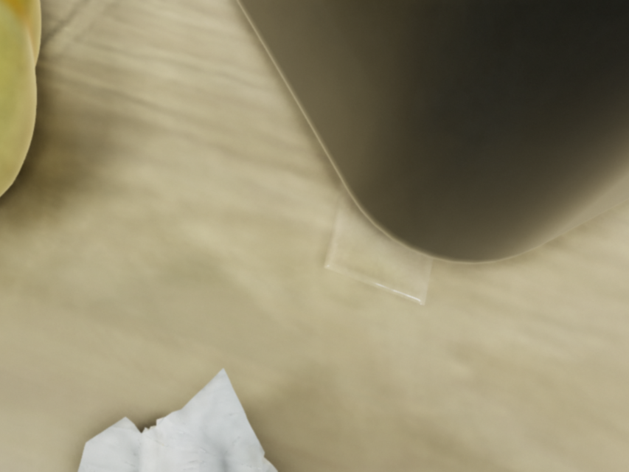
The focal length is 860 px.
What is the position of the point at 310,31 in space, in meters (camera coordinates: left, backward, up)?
(0.001, -0.187, 0.045)

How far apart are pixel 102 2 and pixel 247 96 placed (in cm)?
5.0

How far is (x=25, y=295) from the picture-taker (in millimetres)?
213

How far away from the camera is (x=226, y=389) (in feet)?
0.545

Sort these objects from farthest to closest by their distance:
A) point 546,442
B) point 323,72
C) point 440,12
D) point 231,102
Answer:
point 231,102 > point 546,442 > point 323,72 > point 440,12

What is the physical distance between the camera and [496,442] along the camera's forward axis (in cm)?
21.3

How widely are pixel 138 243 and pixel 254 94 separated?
0.176 feet

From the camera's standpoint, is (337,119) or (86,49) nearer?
(337,119)

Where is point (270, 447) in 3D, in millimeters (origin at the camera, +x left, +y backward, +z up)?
(11, -206, -51)

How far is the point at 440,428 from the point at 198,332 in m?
0.065

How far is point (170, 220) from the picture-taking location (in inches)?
8.81

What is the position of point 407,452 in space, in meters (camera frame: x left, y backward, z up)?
(-0.023, -0.209, -0.053)

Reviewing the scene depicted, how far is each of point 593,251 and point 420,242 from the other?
0.058 m

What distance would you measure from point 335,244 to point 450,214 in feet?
0.160

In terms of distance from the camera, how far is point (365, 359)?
0.216 meters

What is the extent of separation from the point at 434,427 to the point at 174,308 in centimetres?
7.1

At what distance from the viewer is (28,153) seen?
226 millimetres

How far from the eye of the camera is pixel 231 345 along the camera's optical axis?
21.4cm

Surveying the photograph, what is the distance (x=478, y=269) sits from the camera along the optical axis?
22.8 cm

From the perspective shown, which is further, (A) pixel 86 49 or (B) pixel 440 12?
(A) pixel 86 49

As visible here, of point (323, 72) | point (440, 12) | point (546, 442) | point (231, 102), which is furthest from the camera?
point (231, 102)

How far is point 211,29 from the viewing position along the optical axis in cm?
24.5

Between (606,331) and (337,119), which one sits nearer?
(337,119)
